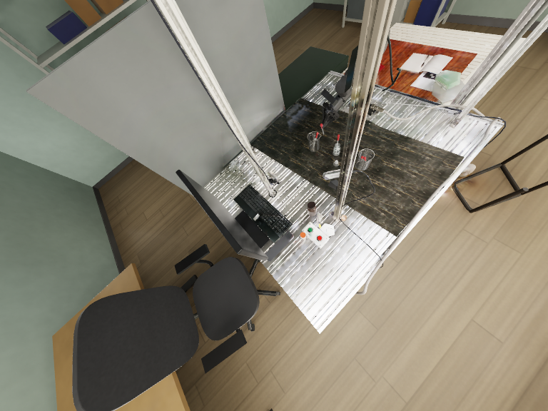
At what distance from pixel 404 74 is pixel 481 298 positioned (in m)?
1.83

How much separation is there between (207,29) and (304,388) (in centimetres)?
237.5

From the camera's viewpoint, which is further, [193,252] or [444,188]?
[193,252]

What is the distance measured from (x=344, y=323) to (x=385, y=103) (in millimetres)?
1720

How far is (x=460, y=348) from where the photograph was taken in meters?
1.14

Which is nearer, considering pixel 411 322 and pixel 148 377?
pixel 148 377

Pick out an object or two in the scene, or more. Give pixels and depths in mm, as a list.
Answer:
- sheet [424,78]: 1272 mm
- open notebook [435,63]: 1282 mm
- computer screen [255,240]: 1014 mm
- switch box [315,235]: 884 mm
- pale green block [449,80]: 1183 mm
- keyboard [247,203]: 1113 mm

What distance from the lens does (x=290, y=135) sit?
4.204 feet

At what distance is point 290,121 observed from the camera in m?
1.33

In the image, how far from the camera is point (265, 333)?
1.46 meters

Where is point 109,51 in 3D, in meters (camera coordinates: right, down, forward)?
(-0.641, -0.600, 0.636)

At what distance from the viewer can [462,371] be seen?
1102 millimetres

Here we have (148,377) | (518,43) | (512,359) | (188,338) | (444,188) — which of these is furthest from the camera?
(518,43)

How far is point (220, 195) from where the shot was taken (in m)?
1.22

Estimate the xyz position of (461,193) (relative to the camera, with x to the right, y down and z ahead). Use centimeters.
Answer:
(172.3, -11.5, 149.9)

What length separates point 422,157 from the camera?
963 millimetres

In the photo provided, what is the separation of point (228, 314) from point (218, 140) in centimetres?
124.2

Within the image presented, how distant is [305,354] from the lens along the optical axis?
1335 millimetres
